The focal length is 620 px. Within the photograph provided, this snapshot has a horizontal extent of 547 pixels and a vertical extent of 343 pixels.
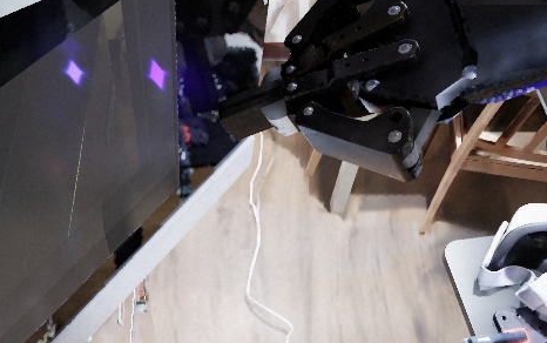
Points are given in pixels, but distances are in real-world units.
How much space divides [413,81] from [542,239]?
896 mm

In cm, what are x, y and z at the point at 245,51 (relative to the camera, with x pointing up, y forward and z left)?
(6.3, 32.8, 1.5)

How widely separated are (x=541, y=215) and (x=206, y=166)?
826mm

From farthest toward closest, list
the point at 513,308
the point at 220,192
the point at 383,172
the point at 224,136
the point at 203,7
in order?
the point at 513,308 → the point at 220,192 → the point at 224,136 → the point at 383,172 → the point at 203,7

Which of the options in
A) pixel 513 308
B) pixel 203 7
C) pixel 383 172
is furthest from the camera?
pixel 513 308

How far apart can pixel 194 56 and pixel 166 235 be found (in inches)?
4.91

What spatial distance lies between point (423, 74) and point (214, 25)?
0.317 ft

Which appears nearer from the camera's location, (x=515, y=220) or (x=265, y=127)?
(x=265, y=127)

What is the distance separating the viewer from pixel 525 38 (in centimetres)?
26.4

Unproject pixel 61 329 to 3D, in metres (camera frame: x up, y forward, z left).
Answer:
(-0.082, 0.315, 0.110)

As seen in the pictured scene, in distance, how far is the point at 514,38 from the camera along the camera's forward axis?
0.865 ft

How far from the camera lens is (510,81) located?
0.905ft

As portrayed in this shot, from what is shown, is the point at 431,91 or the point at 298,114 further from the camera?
the point at 298,114

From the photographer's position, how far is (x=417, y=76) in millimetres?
285

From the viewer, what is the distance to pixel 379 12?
1.002 ft

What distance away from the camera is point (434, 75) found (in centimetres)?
28.1

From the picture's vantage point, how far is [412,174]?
0.28 m

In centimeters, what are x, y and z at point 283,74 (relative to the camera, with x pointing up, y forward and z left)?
(4.9, 31.9, -0.5)

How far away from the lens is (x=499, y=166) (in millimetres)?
2162

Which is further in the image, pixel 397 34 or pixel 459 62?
pixel 397 34

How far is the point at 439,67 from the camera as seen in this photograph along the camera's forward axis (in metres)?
0.28

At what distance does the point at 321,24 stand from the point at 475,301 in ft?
2.69

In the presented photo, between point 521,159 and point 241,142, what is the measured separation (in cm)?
188.0
